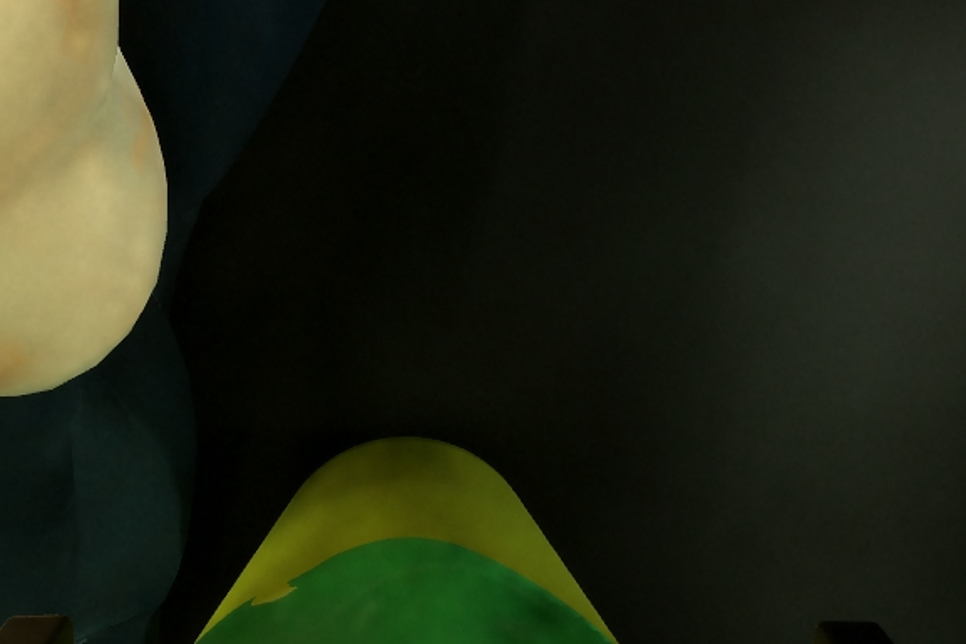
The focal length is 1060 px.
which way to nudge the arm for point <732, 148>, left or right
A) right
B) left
A
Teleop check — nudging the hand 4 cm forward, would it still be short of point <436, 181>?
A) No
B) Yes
B
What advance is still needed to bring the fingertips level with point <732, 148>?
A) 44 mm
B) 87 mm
B
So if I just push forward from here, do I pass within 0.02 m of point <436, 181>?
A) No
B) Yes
A
